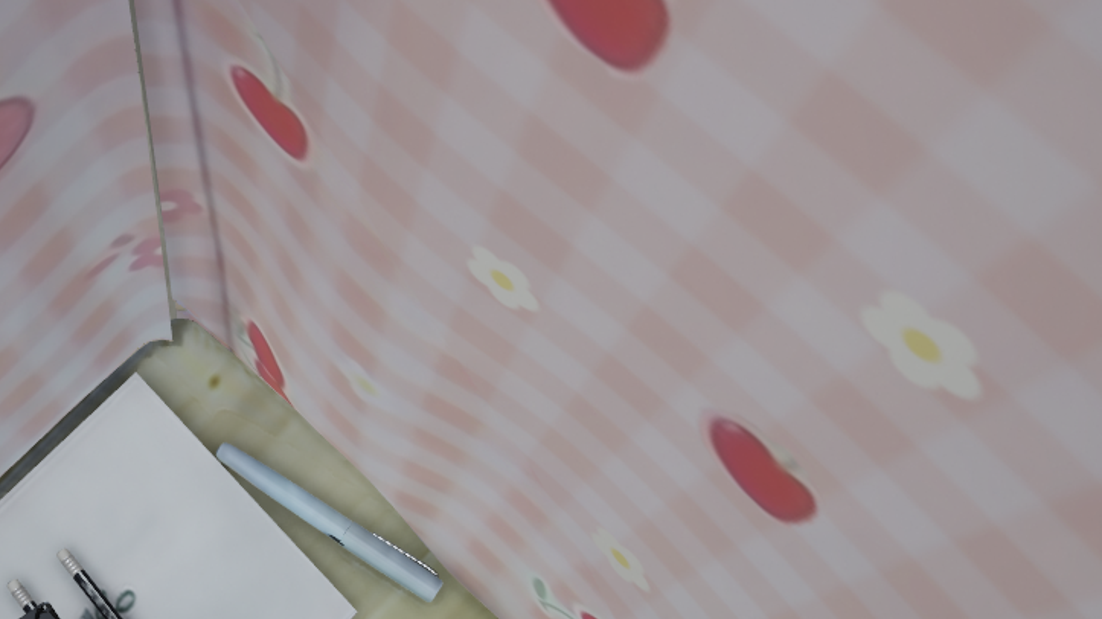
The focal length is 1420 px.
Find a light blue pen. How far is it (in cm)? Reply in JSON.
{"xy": [276, 484], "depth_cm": 76.6}
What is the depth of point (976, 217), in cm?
27.8
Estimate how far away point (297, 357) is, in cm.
68.0
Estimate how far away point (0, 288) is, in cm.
56.3
